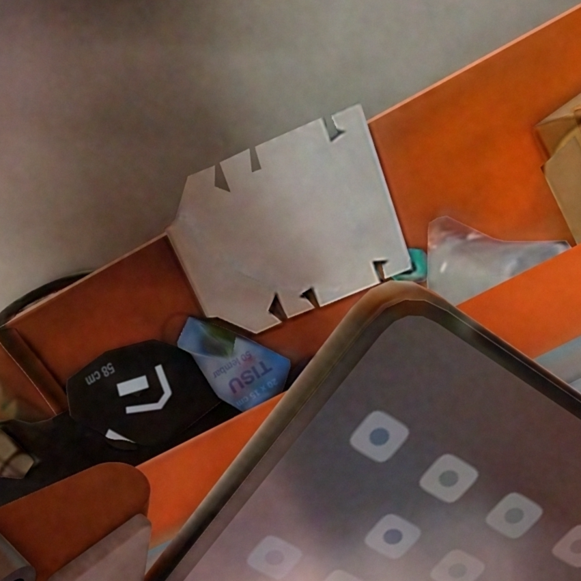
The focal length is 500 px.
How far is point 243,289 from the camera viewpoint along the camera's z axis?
2.751ft

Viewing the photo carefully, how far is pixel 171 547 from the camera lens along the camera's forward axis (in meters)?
0.105

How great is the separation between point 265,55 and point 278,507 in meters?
0.907

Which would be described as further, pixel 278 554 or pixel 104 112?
pixel 104 112

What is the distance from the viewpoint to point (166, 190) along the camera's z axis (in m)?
0.924

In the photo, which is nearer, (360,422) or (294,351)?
(360,422)

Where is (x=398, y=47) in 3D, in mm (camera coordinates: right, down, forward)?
(189, -432, 909)

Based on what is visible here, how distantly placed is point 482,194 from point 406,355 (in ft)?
2.736

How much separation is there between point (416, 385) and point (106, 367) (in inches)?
32.21

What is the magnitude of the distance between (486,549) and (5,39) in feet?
3.289

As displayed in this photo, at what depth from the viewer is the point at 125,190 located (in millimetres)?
914

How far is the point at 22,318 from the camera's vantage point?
0.808 metres

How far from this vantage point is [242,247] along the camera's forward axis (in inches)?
32.19

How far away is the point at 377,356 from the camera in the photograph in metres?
0.091

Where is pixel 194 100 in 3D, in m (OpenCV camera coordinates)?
(-0.173, -0.342, 0.885)

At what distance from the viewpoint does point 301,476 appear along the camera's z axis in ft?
0.318

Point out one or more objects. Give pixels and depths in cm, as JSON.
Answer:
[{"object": "white cardboard sheet", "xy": [345, 211], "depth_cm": 82.3}, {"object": "beige scrap", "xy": [4, 459], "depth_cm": 76.0}]

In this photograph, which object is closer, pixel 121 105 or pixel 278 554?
pixel 278 554
